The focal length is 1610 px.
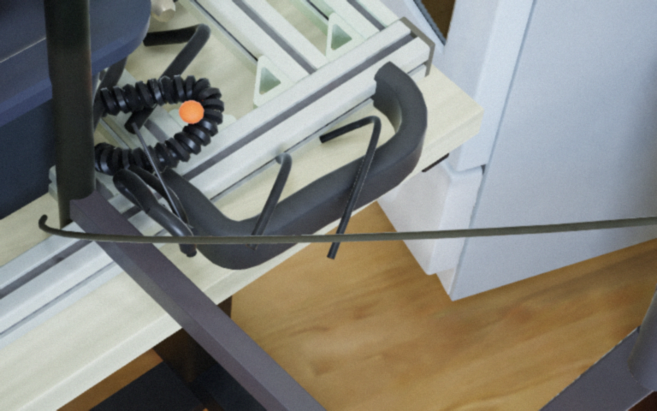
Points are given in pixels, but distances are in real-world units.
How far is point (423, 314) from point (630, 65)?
0.486 metres

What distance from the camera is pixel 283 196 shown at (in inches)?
48.09

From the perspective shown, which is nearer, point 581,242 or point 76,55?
point 76,55

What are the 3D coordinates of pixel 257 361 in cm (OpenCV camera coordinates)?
(-4.7, 10.4, 106.7)

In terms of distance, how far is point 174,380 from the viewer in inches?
78.68

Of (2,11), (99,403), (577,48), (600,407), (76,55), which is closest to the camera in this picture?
(600,407)

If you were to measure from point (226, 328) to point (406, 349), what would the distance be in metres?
1.087

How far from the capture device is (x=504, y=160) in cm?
194.3

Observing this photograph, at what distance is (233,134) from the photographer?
120.6 centimetres

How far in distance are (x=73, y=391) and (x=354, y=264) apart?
1.110 metres

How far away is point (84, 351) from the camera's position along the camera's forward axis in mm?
1128

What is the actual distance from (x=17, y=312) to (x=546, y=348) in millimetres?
1180

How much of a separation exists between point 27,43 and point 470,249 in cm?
110.5

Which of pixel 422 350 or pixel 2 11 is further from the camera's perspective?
pixel 422 350

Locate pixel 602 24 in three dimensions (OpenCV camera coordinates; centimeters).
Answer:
(30.6, -20.2, 179.3)

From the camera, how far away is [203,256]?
1.183m

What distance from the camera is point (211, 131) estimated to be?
45.42 inches

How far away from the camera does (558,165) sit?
2.004 m

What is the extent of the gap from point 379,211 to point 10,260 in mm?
1188

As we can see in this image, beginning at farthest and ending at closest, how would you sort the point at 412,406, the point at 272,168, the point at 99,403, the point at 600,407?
the point at 412,406 > the point at 99,403 > the point at 272,168 > the point at 600,407

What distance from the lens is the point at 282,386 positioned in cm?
105.7

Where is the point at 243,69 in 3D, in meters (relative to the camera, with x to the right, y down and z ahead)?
(-0.068, -0.109, 1.293)

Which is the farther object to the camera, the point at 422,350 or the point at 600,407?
the point at 422,350
